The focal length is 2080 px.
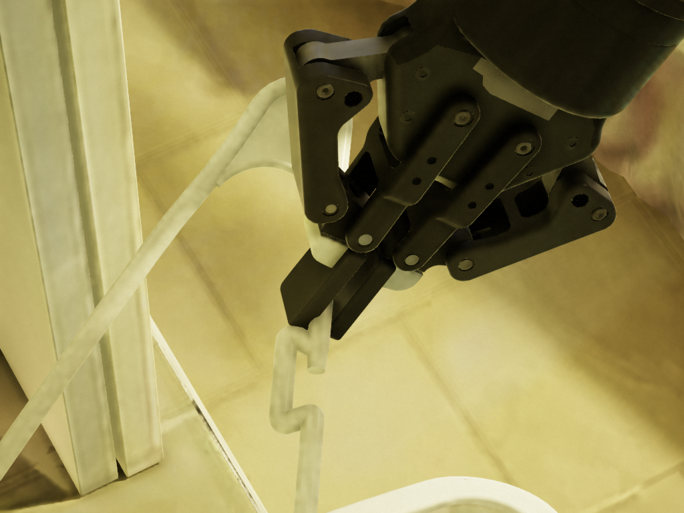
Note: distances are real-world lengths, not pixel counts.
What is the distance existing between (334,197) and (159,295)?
163.6 centimetres

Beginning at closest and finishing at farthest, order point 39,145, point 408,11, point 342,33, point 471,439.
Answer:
point 408,11 → point 39,145 → point 471,439 → point 342,33

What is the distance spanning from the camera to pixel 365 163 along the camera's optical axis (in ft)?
2.264

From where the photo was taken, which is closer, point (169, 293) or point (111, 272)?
point (111, 272)

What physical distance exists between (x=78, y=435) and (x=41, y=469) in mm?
118

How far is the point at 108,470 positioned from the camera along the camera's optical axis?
5.629 ft

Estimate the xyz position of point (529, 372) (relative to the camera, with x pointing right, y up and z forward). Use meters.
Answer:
(0.203, -0.126, 2.252)

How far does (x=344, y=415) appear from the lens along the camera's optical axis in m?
2.218

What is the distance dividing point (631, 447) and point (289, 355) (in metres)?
1.552

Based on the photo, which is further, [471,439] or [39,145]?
[471,439]

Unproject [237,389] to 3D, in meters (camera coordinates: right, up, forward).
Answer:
(-0.112, -0.142, 2.231)

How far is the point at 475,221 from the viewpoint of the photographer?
71.5 centimetres

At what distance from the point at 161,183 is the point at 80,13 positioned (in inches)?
45.32

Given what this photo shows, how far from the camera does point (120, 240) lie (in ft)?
4.722

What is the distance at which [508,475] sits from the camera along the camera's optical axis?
218.6cm

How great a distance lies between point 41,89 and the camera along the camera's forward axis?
126.4 centimetres

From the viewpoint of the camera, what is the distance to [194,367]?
224.3cm
